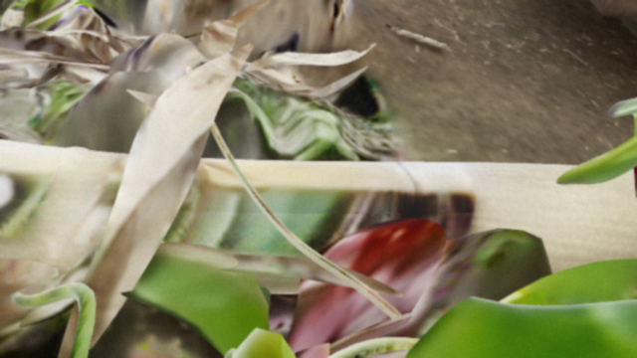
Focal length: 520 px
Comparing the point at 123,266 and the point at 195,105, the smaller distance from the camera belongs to the point at 123,266.
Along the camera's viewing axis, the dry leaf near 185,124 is 23 cm out.
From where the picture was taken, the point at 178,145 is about 22 cm away.
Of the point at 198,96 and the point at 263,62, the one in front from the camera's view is the point at 198,96.
